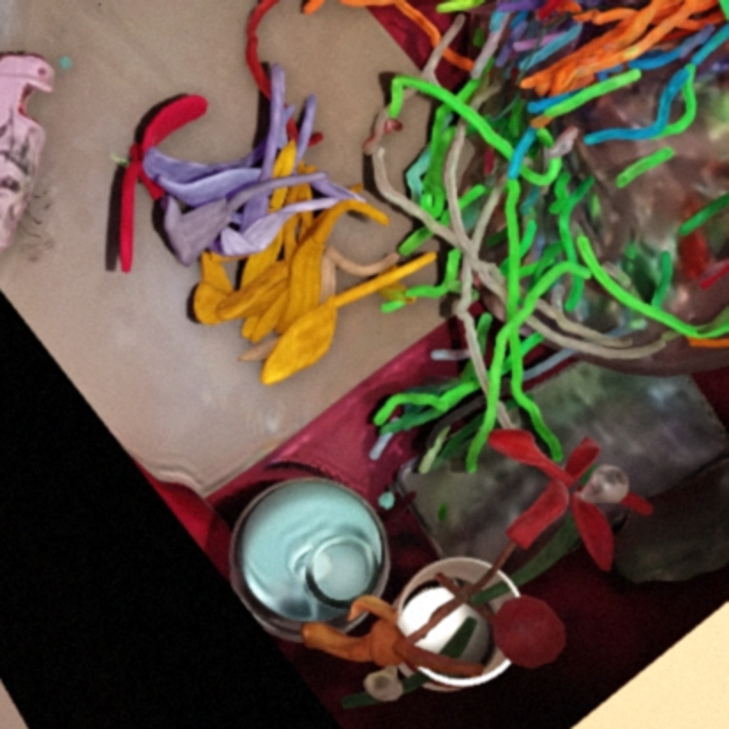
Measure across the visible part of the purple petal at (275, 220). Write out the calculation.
Real size ≈ 7.0 cm
Endpoints: (222, 247), (344, 188)
Apparent size = √((344 - 222)² + (247 - 188)²) = 136 px
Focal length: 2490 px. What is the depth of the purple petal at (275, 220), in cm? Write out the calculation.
Depth = focal length · real size / apparent size = 2490 · 7.0 / 136 = 128.2 cm
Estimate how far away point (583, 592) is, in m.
1.290
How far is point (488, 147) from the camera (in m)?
1.312
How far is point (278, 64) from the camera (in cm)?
130.1
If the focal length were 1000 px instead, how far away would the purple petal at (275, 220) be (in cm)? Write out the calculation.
Depth = focal length · real size / apparent size = 1000 · 7.0 / 136 = 51.5 cm
